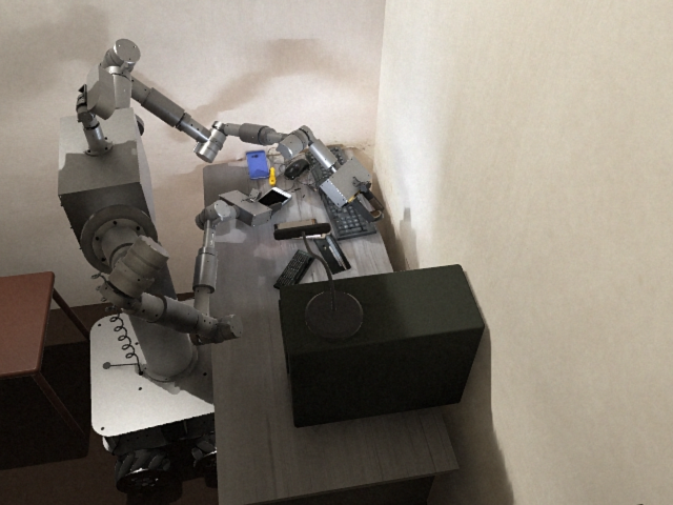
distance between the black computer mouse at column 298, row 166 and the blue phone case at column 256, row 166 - 16 centimeters
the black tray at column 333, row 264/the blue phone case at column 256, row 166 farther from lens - The blue phone case
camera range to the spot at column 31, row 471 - 222 centimeters
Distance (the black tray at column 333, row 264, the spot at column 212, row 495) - 95 centimeters
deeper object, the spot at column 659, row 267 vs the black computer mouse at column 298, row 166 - The black computer mouse at column 298, row 166
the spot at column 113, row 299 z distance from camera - 124 centimeters
